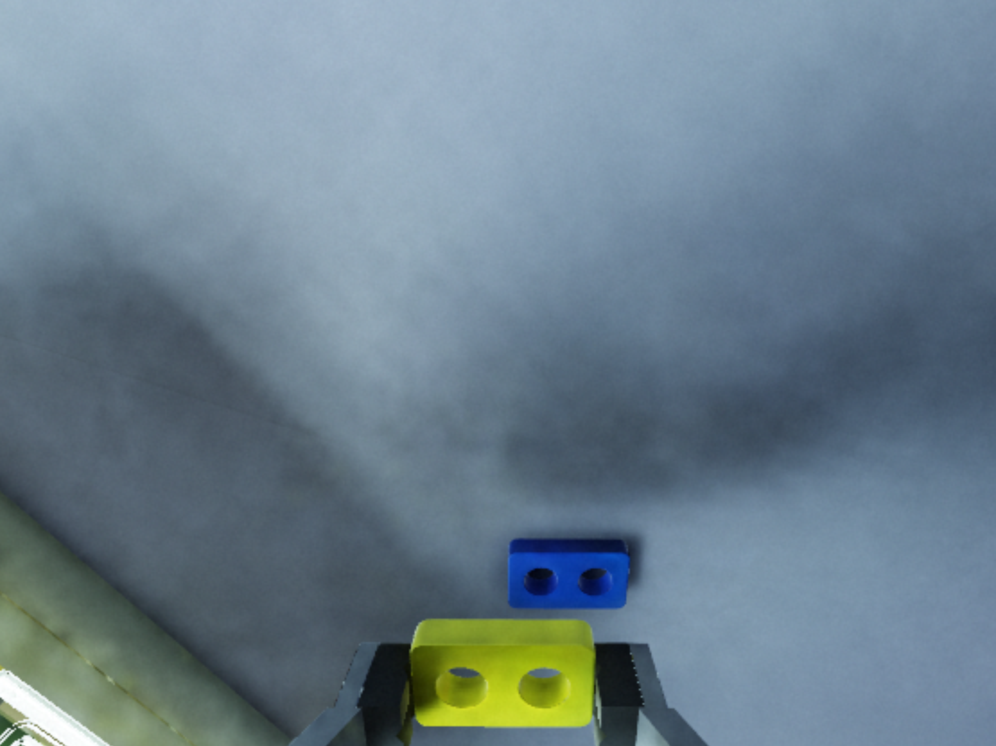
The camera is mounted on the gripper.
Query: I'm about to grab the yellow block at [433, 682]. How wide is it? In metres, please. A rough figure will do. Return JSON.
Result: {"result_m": 0.03}
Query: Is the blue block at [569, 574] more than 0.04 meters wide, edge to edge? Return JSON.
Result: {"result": false}
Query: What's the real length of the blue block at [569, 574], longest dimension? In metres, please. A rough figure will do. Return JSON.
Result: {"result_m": 0.04}
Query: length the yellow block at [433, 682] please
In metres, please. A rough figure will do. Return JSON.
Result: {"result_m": 0.04}
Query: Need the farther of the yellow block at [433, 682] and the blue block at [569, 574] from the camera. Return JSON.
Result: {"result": "blue block"}
